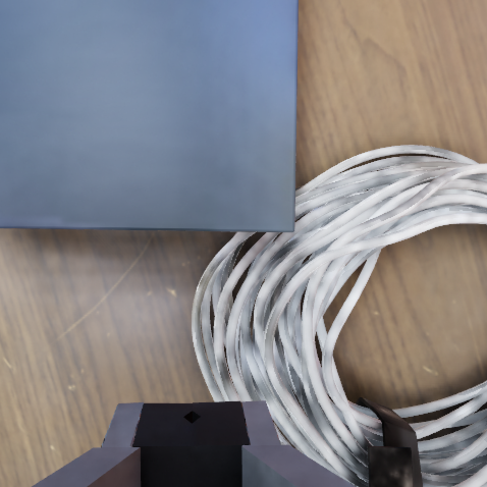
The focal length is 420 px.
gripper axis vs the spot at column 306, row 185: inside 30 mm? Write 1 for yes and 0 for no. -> 0
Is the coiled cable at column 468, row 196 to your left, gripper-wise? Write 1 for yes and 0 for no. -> 0
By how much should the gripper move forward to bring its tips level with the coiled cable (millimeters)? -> 91
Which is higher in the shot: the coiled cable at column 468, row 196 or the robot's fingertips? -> the coiled cable at column 468, row 196
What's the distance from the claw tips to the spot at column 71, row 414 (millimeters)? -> 166
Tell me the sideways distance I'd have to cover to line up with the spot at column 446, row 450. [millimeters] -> right by 121
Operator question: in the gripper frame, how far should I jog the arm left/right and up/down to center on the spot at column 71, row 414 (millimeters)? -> left by 66; down by 68
